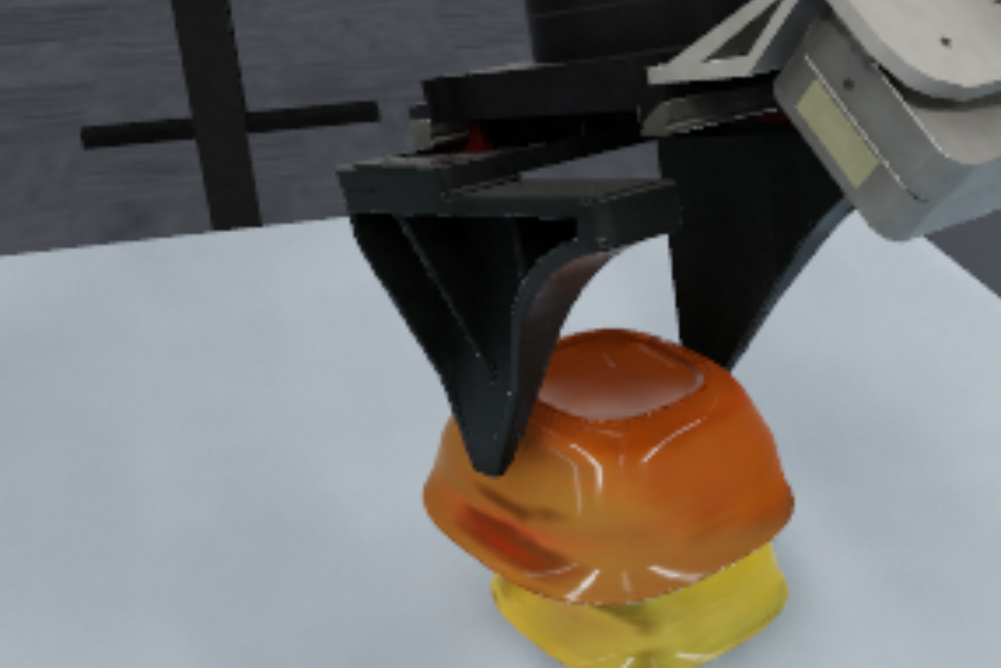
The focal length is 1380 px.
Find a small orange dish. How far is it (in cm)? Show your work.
Location: (607, 512)
Edge pixels: (486, 567), (741, 384)
Size in pixels = √((741 − 486)² + (567 − 384)²) = 314 px
Physical size ≈ 8.5 cm
Distance = focal length × physical size / size in pixels = 1380 × 8.5 / 314 = 37.4 cm
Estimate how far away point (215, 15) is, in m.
1.855
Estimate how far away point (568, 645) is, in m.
0.459
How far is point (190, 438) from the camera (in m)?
0.595
